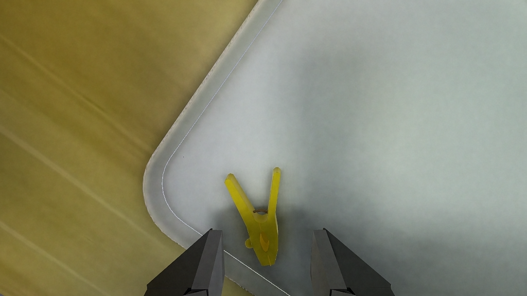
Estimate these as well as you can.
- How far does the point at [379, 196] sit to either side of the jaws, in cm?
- right: 6.5 centimeters
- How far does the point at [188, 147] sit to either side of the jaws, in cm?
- left: 4.5 centimeters
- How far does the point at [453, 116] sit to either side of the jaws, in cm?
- right: 10.0 centimeters
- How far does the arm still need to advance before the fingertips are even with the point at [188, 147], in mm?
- 37 millimeters
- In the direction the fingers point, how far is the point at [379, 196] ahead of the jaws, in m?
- 0.030 meters
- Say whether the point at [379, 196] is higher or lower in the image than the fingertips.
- higher
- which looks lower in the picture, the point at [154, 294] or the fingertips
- the point at [154, 294]
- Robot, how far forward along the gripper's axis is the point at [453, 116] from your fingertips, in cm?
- 3.2 centimeters
